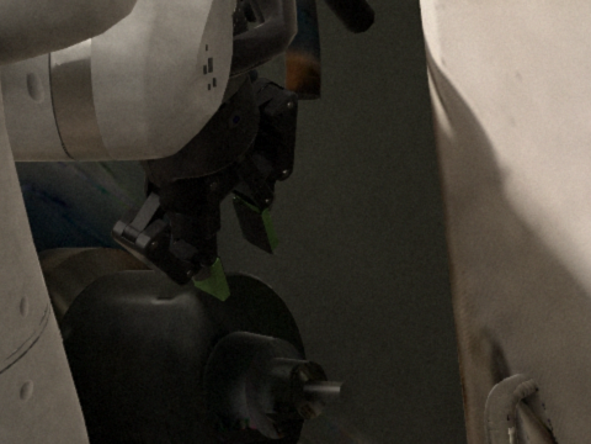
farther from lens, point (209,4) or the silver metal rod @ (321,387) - the silver metal rod @ (321,387)
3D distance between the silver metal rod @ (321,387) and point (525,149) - 0.62m
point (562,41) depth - 1.38m
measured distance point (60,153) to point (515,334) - 0.24m
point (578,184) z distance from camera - 1.38m
